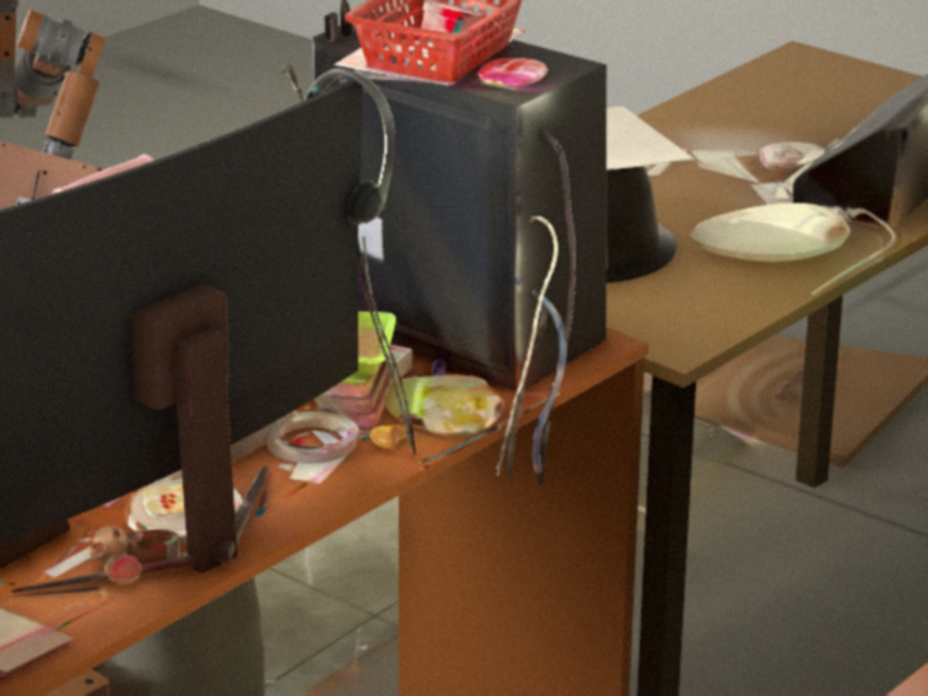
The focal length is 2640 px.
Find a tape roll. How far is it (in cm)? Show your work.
Location: (289, 448)
Endpoints: (268, 437), (358, 437)
Apparent size = 358 − 268 = 90 px
Actual size ≈ 10.0 cm
Depth = focal length × actual size / apparent size = 2640 × 10.0 / 90 = 293.3 cm
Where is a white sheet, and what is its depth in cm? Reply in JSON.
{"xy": [644, 139], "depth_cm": 354.2}
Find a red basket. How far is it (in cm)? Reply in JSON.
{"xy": [448, 63], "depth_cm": 297.5}
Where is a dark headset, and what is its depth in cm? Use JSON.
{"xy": [373, 203], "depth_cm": 284.2}
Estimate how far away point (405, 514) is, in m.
3.581
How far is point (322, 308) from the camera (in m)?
2.867
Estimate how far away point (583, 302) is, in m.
3.146
